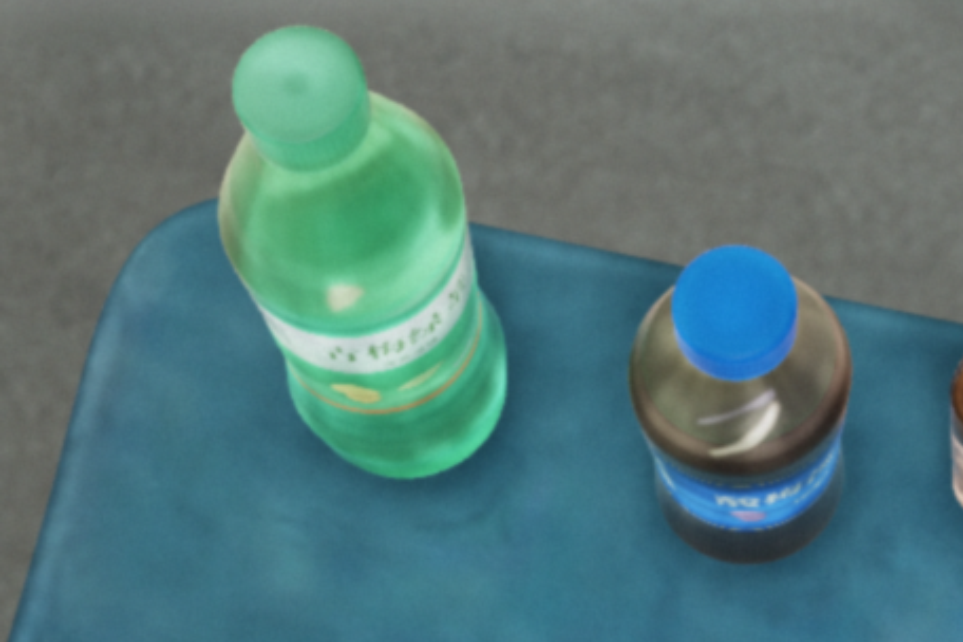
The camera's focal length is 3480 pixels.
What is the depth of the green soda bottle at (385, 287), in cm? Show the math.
Real size: about 5.5 cm
Endpoints: (270, 327), (472, 258)
Size in pixels = sqrt((472 - 270)^2 + (327 - 258)^2) = 213 px
Depth = focal length * real size / size in pixels = 3480 * 5.5 / 213 = 89.9 cm
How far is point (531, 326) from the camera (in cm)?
102.5
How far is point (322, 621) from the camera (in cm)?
99.4
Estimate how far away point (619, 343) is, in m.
1.023
